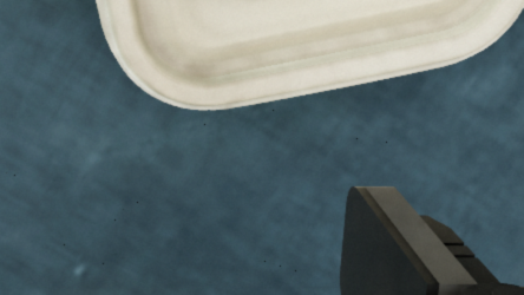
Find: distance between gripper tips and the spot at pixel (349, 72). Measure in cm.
around 12.4 cm
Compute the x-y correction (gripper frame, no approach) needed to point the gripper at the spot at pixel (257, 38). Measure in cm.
4.6 cm right and 1.1 cm up
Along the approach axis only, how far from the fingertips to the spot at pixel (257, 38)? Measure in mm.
around 101 mm
